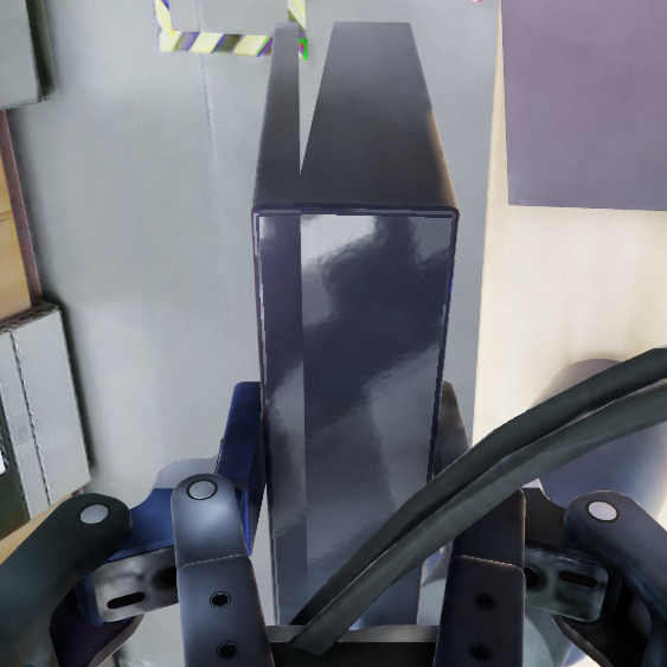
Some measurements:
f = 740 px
Point (569,361) farther than point (333,269) by?
Answer:
34.7 centimetres
How much further from the camera does point (549,210) appear to be than point (160,511)?
Answer:
30.9 centimetres
In this picture, how far from the camera is point (483,511)?
Answer:
10.1 centimetres
Distance of point (520,166) from the lens?
Answer:
42.6 centimetres
